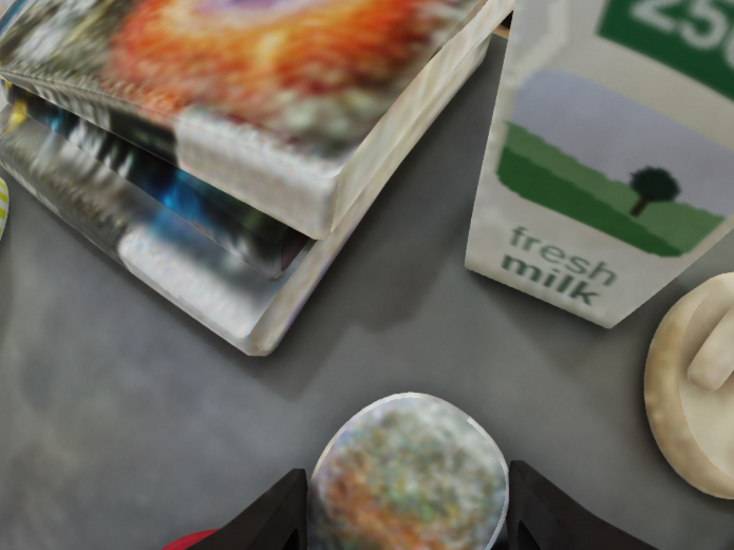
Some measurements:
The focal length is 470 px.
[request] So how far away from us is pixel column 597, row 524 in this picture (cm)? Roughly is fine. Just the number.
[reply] 6
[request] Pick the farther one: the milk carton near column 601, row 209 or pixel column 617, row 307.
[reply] pixel column 617, row 307
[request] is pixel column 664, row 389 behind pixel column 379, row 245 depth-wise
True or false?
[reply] False
